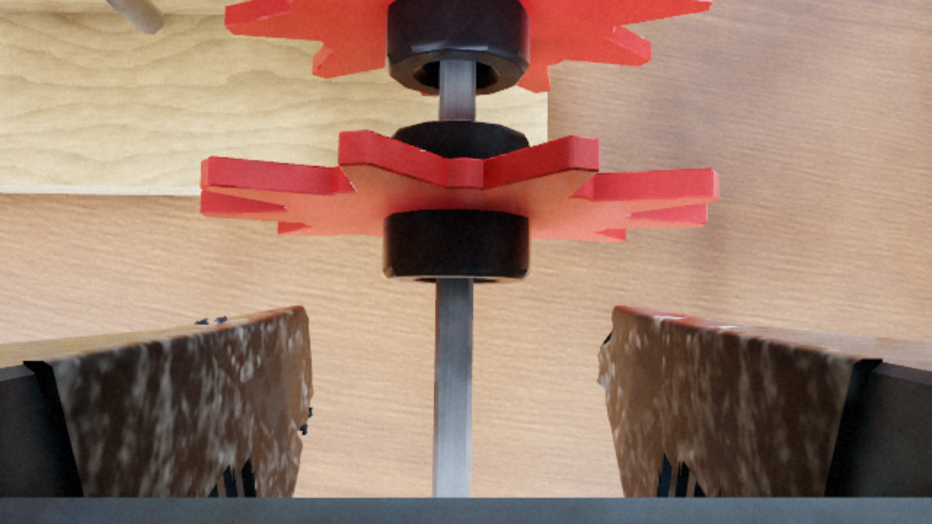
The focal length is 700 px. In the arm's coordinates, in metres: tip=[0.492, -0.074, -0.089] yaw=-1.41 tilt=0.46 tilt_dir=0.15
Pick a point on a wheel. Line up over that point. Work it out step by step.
Wheel: pixel (449, 208)
Spot straight below the gripper: (462, 342)
Gap right in the picture ≈ -0.002 m
Gap up in the picture ≈ 0.021 m
Picture right, in the arm's axes = (cos(yaw), sin(yaw)) = (cos(-1.41), sin(-1.41)) = (0.160, -0.987)
Picture up, in the arm's axes = (-sin(yaw), cos(yaw)) = (0.987, 0.160)
Move = gap right × picture right + gap up × picture up = -0.002 × (0.160, -0.987) + 0.021 × (0.987, 0.160) = (0.020, 0.005) m
Target = tip + move = (0.492, -0.074) + (0.020, 0.005) = (0.512, -0.069) m
Distance to move = √(0.020² + 0.005²) = 0.021 m
Lined up before moving (within 0.02 m)? 0.021 ≥ 0.02, so no
